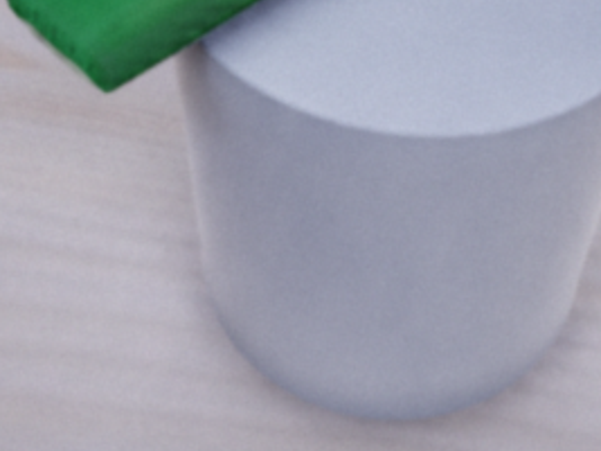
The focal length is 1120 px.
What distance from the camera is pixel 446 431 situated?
9.17 inches

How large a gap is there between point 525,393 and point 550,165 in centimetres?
8.3

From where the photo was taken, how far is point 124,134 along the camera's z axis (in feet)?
0.909

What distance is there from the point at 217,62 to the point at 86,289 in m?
0.103

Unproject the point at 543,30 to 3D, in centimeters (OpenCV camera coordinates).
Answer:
(3.6, -2.9, 16.5)

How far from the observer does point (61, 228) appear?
26.2 cm

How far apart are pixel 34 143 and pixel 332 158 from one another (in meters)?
0.131

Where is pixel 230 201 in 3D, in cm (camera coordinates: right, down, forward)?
(-1.2, -0.4, 19.4)

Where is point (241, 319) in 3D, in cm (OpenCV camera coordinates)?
(-1.1, 1.9, 22.9)

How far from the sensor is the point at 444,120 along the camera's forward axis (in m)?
0.156

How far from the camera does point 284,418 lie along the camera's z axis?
23.6 centimetres

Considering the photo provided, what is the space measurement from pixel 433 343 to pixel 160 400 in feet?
0.207

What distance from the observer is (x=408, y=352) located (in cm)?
20.9

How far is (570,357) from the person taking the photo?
0.241 meters

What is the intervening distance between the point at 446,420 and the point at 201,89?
3.81 inches

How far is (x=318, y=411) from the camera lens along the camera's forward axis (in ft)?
0.775

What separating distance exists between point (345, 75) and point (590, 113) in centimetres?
3.7

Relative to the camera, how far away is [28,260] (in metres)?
0.258
